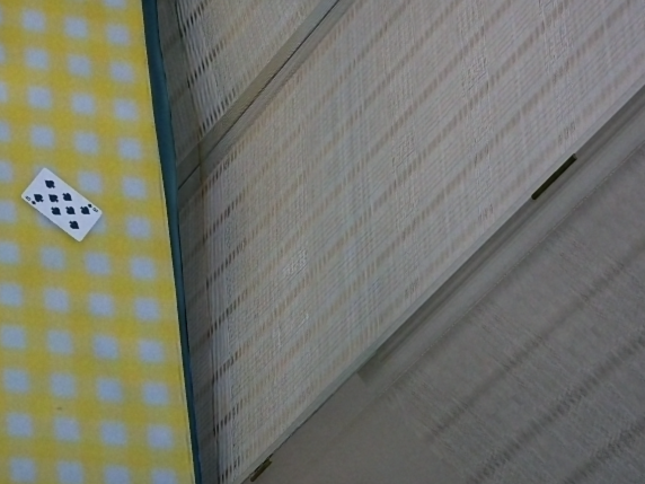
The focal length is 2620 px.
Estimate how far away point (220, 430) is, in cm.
306.1
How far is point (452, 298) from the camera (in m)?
2.549
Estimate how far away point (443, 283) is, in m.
2.554
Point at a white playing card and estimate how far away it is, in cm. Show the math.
Position in the image: (56, 196)
Edge pixels: (32, 181), (91, 227)
Span in pixels = √((91 - 32)² + (227 - 181)²) = 75 px
Actual span ≈ 8.7 cm
Depth = focal length × actual span / span in pixels = 2620 × 8.7 / 75 = 303.9 cm
